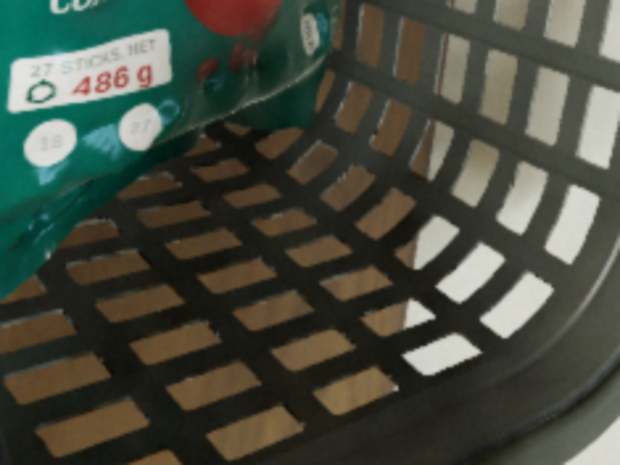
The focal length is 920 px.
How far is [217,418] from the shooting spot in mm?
262

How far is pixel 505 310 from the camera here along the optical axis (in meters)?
0.574

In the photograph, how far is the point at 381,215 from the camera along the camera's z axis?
0.597 meters

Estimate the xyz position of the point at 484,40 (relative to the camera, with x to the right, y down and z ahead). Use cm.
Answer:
(6.3, -6.9, 32.6)

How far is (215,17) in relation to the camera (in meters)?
0.291

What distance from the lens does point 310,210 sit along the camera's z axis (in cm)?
36.3

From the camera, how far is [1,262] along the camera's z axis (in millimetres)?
287

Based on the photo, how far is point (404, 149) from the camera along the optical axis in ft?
1.189

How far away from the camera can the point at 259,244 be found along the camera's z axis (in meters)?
0.341

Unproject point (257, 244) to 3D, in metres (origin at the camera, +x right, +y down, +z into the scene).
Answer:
(-0.018, 0.004, 0.341)

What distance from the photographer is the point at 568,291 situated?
0.306 meters
